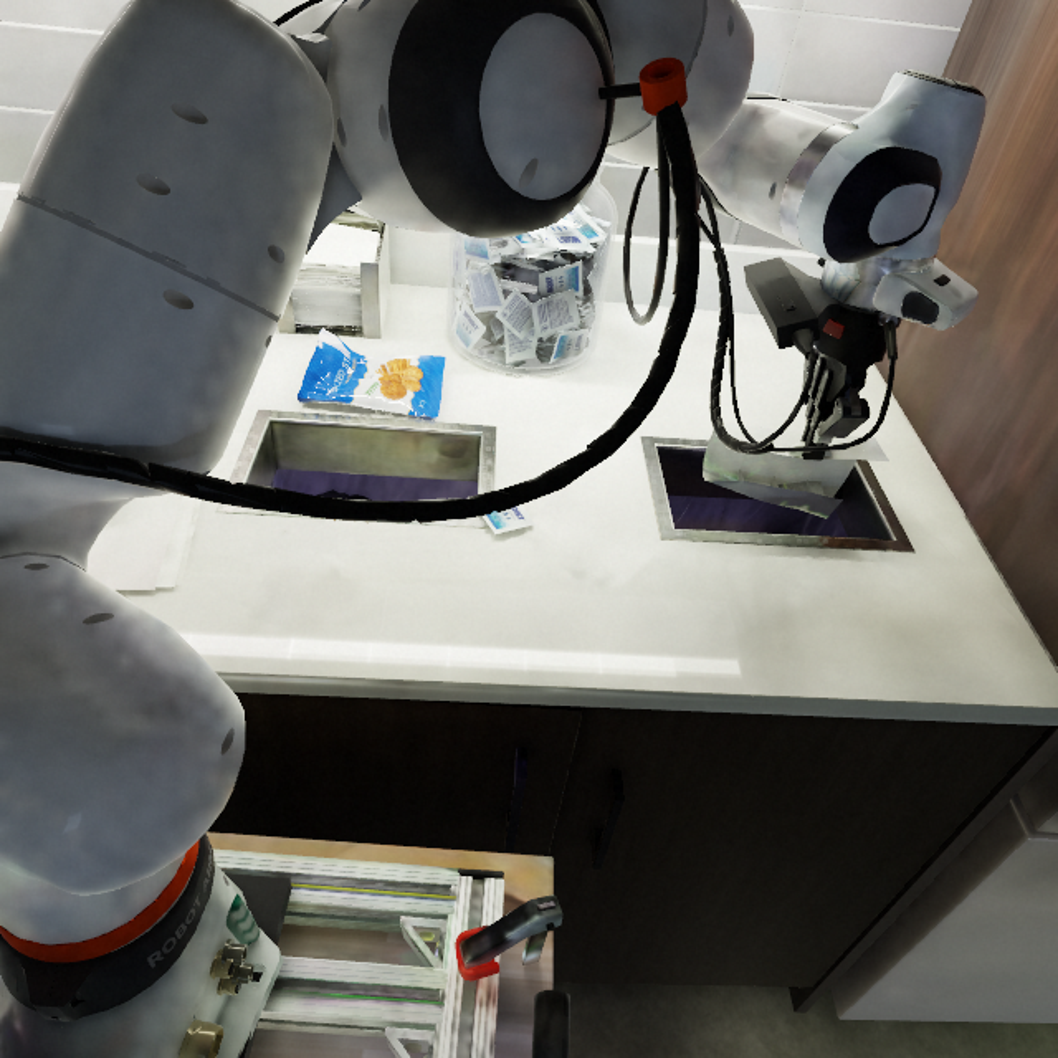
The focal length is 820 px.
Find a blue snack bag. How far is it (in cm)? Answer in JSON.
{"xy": [319, 381], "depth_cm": 101.2}
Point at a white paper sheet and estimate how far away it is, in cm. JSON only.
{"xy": [172, 552], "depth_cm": 80.2}
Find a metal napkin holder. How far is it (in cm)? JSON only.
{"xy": [372, 275], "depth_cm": 107.5}
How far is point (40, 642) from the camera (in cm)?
31.5
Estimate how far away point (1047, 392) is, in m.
0.845
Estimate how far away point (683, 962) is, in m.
1.207
